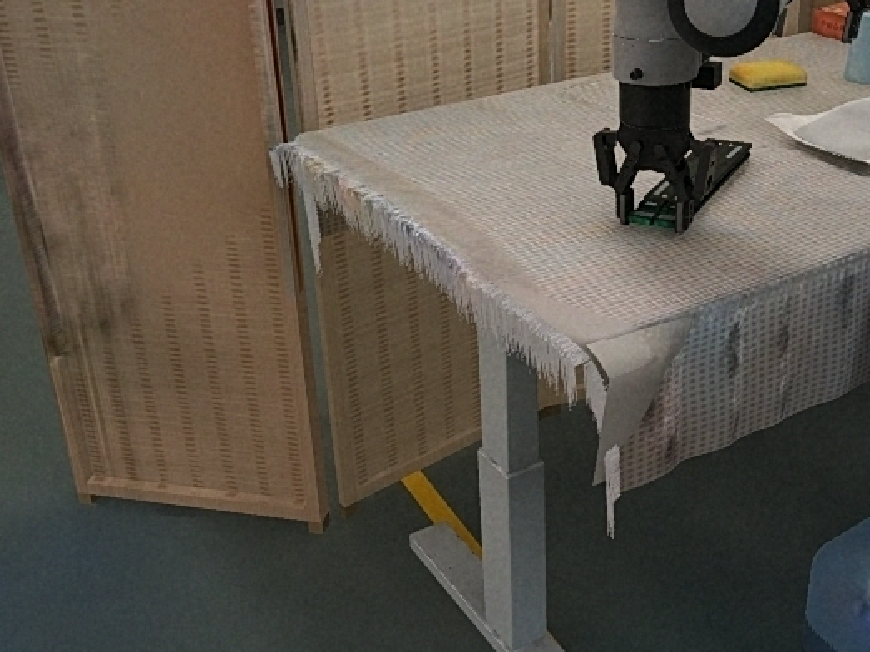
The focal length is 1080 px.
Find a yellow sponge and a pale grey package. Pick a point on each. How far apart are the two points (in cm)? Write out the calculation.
Yellow sponge: pixel (756, 80), depth ≈ 164.6 cm
Pale grey package: pixel (859, 120), depth ≈ 142.7 cm
Offset in the image plane ≈ 12.9 cm
Depth offset = 164.6 − 142.7 = 21.9 cm
Straight-line distance = √(offset in the image plane² + depth offset²) = √(12.9² + 21.9²) = 25.4 cm
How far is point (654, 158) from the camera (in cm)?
115.0
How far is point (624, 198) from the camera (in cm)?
118.8
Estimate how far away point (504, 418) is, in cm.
139.4
